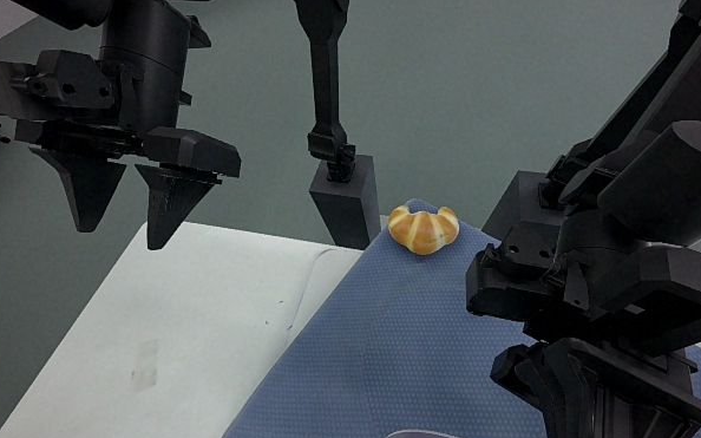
Depth-wise, which is further back, the bread seen at (439, 233) or point (122, 36)?
bread seen at (439, 233)

What is the distance between the bread seen at (439, 233) and point (113, 319), measured point to point? Report lengths in cm. Roughly is fine. Digits only.
55

Point (162, 432) is how far from the camera? Report lengths in cm. Roughly is fine. Digits only.
36

Looking at this photo, what's the depth of point (113, 319)? Report lengths in cm. Roughly is fine. Digits only.
46

